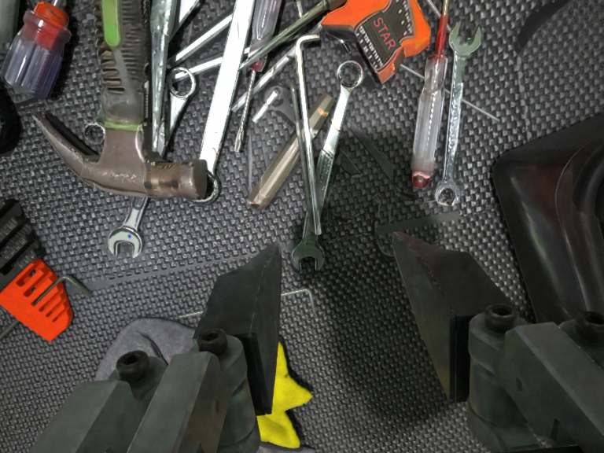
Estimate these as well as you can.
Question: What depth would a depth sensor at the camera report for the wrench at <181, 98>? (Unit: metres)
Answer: 0.269

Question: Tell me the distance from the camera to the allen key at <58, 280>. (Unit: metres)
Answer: 0.296

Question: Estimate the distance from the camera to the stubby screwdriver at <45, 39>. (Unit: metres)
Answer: 0.249

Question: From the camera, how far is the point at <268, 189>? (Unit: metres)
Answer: 0.277

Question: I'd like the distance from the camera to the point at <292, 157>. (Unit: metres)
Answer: 0.273

